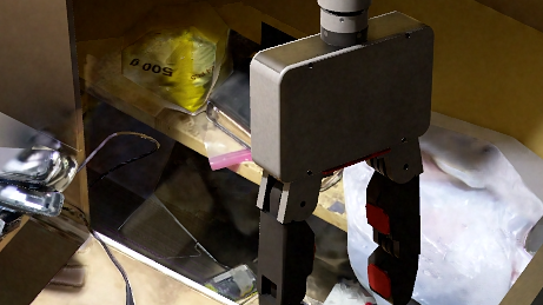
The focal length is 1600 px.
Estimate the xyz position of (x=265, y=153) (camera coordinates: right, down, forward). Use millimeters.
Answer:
(-5, 1, 1425)

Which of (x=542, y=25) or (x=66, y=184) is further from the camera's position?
(x=542, y=25)

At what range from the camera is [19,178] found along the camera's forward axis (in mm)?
1725

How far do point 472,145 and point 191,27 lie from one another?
392 millimetres

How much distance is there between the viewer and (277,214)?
1.458 m

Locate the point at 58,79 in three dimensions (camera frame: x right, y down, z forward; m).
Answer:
(-0.229, -0.078, 1.722)

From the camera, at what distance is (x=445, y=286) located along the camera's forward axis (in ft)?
6.254

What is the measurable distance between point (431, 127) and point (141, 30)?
407 mm

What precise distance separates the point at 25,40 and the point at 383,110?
44.5cm

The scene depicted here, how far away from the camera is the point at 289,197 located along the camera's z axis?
143.7 centimetres

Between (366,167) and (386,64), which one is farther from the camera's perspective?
(366,167)

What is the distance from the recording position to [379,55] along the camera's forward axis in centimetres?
143.4

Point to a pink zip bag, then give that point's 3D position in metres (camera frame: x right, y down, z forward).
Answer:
[226,153], at (-0.058, 0.002, 2.078)

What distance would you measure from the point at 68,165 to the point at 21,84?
0.103 meters

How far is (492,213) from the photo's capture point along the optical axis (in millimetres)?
1922

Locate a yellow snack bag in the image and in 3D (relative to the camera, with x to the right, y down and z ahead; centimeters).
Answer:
[170,41], at (-13.0, -14.2, 206.2)

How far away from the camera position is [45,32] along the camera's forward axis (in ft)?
5.498

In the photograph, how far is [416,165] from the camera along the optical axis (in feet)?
4.988
